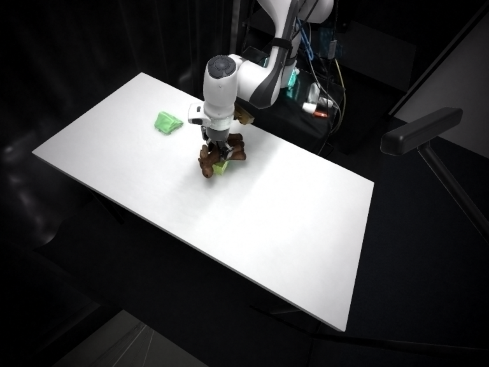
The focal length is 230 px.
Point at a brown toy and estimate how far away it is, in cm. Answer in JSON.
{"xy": [211, 159], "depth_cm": 80.7}
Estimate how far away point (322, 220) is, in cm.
86.6
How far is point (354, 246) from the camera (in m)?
0.831
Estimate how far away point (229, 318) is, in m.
1.304
